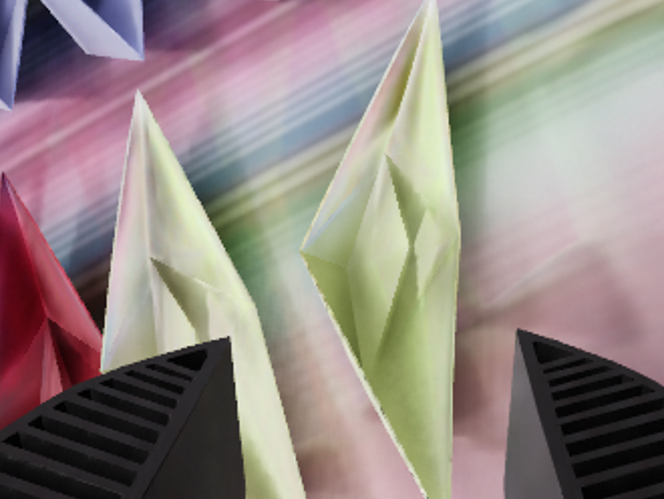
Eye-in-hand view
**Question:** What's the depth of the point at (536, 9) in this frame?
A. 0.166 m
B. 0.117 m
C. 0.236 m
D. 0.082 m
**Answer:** A.

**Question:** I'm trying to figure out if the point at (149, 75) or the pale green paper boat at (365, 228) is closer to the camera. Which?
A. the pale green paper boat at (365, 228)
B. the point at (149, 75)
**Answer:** A.

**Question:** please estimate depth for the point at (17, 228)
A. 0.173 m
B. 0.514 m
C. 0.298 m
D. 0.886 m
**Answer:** A.

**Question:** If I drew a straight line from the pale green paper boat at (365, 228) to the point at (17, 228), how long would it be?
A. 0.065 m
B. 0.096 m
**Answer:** A.

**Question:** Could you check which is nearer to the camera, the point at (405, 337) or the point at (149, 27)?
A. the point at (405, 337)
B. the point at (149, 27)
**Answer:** A.

